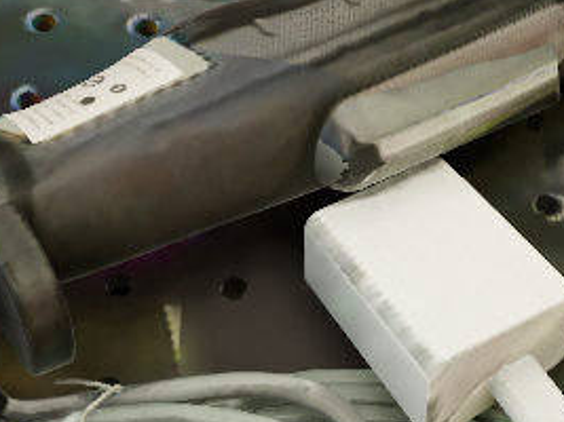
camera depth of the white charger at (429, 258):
24.5 centimetres
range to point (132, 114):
23.3 centimetres
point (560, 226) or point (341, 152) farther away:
point (560, 226)
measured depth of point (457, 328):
23.3 centimetres
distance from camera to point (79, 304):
26.9 centimetres
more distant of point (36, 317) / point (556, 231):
point (556, 231)
